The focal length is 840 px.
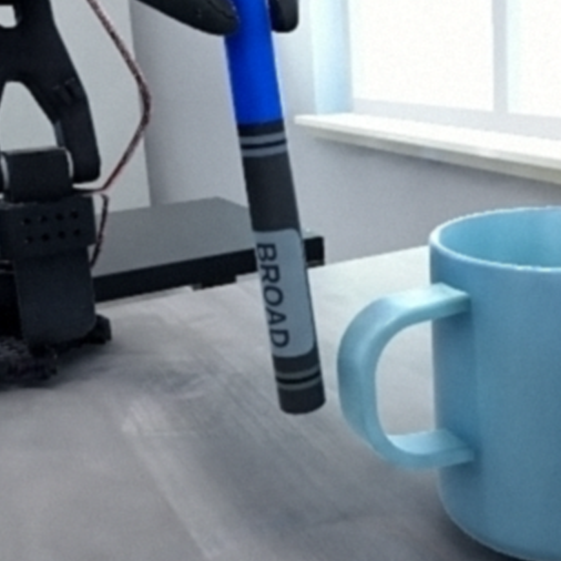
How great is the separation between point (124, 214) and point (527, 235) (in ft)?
3.849

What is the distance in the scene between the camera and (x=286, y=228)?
0.248 m

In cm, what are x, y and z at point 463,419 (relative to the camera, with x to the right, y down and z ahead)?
(6.3, 4.8, 28.8)

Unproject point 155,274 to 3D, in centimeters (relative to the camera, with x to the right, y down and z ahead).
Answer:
(-15.8, -1.0, 111.2)

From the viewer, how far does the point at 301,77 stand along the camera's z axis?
1891mm

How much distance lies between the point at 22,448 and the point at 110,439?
0.133 ft

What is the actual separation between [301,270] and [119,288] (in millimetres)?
867

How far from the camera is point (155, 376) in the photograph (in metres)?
0.499

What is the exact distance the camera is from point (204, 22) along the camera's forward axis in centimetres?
22.9

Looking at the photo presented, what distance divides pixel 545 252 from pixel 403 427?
119 mm

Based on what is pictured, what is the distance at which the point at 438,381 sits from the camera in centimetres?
30.2

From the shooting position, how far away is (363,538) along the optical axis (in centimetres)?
32.5

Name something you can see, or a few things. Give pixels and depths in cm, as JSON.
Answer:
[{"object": "blue capped marker", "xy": [275, 248], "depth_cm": 24.9}, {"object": "light blue mug", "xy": [554, 456], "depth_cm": 26.9}]

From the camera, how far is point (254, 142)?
24.1cm

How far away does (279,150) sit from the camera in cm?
24.3
